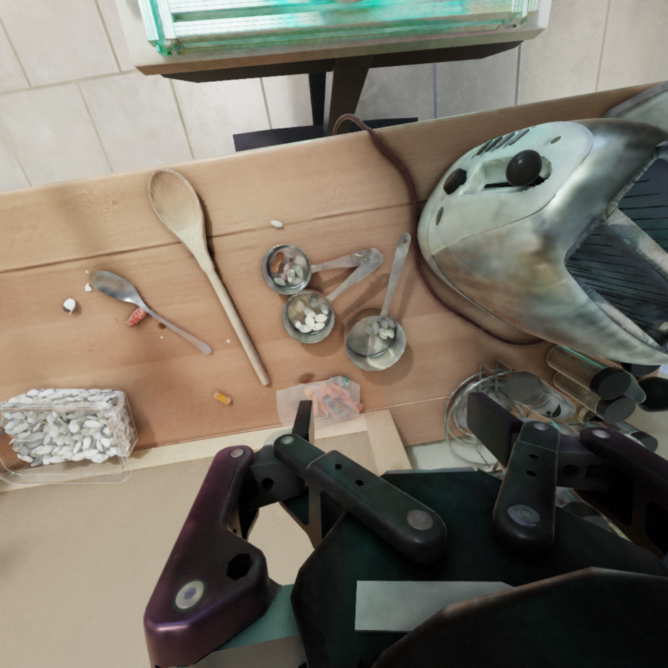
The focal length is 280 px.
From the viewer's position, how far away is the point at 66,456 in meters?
0.405

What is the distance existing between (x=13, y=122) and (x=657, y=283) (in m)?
1.734

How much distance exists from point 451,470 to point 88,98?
1.522 m

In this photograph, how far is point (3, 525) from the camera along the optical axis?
37.3 cm

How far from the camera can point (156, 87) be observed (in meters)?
0.967

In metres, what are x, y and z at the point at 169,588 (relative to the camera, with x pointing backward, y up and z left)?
(-0.057, -0.052, 0.034)

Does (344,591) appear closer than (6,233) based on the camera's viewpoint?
Yes

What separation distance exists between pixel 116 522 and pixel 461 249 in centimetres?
52.3

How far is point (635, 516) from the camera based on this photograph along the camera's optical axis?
0.087 m

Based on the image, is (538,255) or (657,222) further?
(657,222)

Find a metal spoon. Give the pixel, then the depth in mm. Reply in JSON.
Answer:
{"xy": [128, 290], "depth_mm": 367}

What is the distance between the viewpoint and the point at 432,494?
0.081 metres

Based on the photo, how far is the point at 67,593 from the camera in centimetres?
29.0

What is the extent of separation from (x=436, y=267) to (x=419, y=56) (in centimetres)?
38.4

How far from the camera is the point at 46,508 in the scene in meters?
0.387

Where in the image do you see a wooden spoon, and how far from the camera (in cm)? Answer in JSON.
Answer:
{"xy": [163, 185], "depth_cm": 31.7}

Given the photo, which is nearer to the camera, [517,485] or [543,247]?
[517,485]

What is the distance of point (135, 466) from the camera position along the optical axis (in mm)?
431

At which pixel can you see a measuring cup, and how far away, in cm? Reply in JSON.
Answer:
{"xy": [303, 303], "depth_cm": 38.9}

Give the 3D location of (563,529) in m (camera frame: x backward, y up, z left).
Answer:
(-0.068, -0.048, -0.057)
